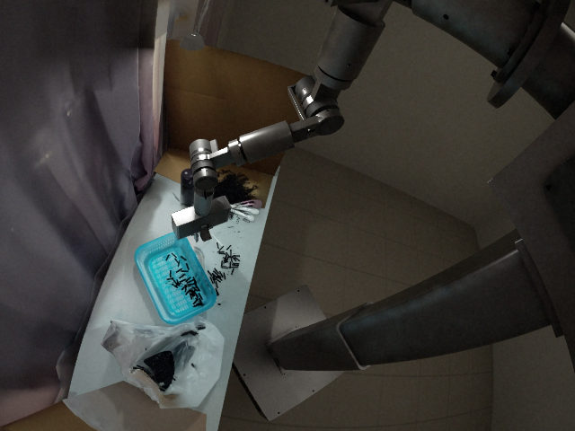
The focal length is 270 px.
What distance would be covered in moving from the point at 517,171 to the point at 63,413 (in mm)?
1119

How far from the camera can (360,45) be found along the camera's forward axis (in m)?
0.409

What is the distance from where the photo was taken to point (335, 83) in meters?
0.505

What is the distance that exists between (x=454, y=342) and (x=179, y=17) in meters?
1.189

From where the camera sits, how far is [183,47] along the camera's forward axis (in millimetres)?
500

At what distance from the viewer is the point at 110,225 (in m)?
0.791

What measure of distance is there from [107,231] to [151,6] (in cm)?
69.5

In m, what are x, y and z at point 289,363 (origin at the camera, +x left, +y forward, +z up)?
(-0.009, 1.000, -0.616)

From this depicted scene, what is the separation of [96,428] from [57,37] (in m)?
0.997

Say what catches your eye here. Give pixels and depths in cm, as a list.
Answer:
- plastic bag [151,340]: 65.6 cm
- blue plastic basket [154,251]: 85.7 cm

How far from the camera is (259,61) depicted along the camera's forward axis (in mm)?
761

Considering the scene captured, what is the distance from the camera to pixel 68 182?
47.9 cm

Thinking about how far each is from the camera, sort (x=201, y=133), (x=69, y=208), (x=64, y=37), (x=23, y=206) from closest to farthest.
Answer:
(x=64, y=37) → (x=23, y=206) → (x=69, y=208) → (x=201, y=133)

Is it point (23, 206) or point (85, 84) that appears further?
point (85, 84)

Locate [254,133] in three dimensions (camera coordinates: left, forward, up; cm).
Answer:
(7.4, 58.3, 18.6)

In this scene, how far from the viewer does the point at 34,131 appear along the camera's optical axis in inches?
12.40

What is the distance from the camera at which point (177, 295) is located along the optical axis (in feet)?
2.705
